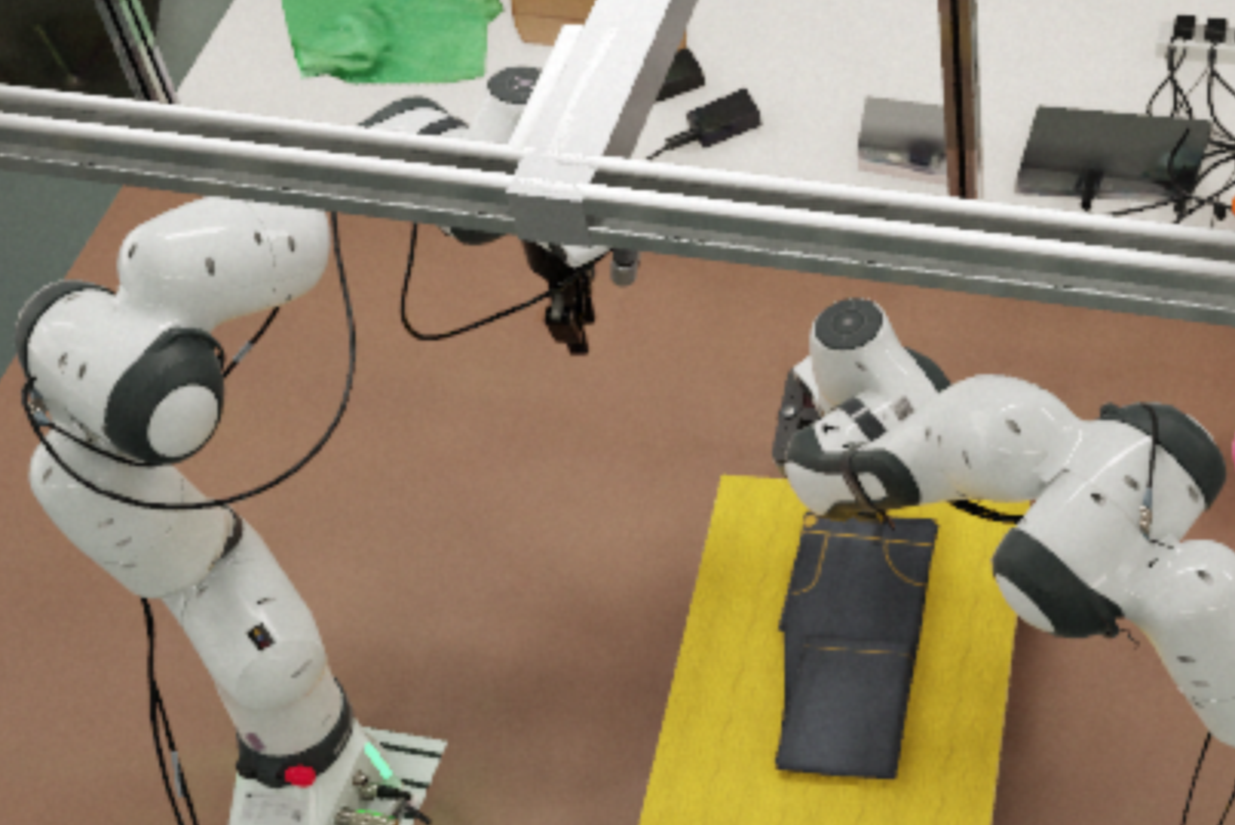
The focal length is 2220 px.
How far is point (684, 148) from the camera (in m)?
3.100
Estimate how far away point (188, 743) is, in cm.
250.5
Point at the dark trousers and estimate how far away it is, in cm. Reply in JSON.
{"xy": [856, 645], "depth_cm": 239.6}
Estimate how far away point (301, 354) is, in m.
2.881
